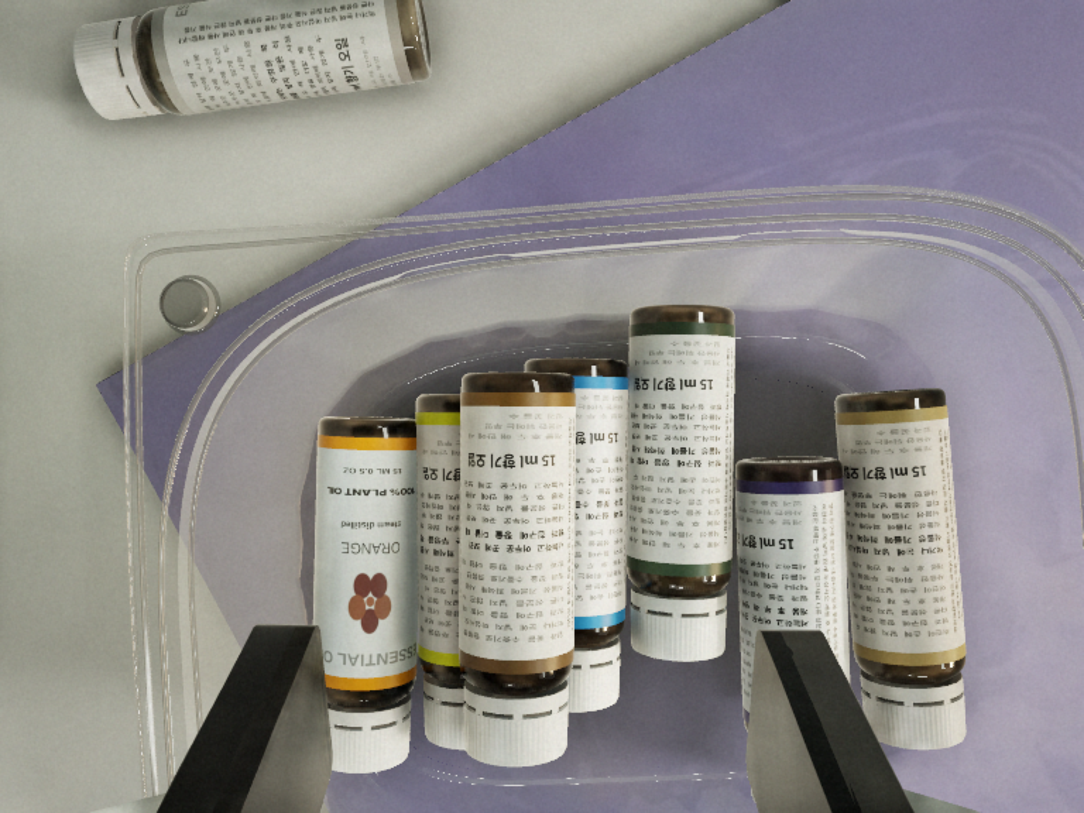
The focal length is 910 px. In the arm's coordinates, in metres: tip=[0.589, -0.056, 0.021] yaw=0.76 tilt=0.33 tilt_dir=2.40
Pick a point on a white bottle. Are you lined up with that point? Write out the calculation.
White bottle: pixel (539, 472)
Spot straight below the gripper: (548, 578)
Offset right in the image ≈ -0.002 m
Offset up in the image ≈ 0.021 m
Image right, in the arm's axes = (cos(yaw), sin(yaw)) = (cos(0.76), sin(0.76)) = (0.725, 0.689)
Image up, in the arm's axes = (-sin(yaw), cos(yaw)) = (-0.689, 0.725)
Move = offset right × image right + offset up × image up = -0.002 × (0.725, 0.689) + 0.021 × (-0.689, 0.725) = (-0.016, 0.014) m
Goal = tip + move = (0.589, -0.056) + (-0.016, 0.014) = (0.573, -0.042) m
Length of the move = √((-0.016)² + 0.014²) = 0.021 m
Lined up (within 0.02 m)? 0.021 ≥ 0.02, so no
